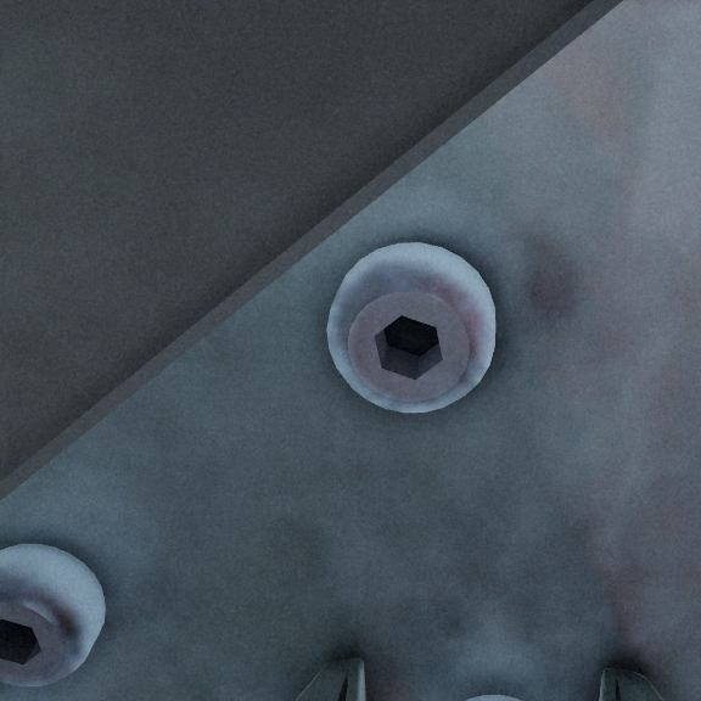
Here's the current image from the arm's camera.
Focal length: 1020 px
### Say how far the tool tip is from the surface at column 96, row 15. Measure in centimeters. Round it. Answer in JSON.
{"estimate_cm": 8}

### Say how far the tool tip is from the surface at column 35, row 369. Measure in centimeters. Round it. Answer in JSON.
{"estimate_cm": 7}

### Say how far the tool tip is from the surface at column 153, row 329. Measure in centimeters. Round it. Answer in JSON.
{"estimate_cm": 6}

